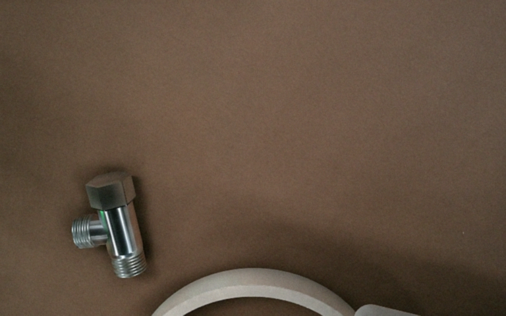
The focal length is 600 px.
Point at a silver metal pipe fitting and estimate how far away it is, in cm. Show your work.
Pixel: (119, 208)
Edge pixels: (97, 175), (111, 262)
Apparent size = sqrt((111 - 97)**2 + (262 - 175)**2) = 88 px
Physical size ~ 5.2 cm
Distance = focal length * physical size / apparent size = 600 * 5.2 / 88 = 35.5 cm
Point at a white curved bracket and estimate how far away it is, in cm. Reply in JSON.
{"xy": [204, 293], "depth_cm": 33.9}
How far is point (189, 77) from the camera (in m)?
0.336
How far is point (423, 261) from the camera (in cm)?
35.5
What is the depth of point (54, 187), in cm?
35.4
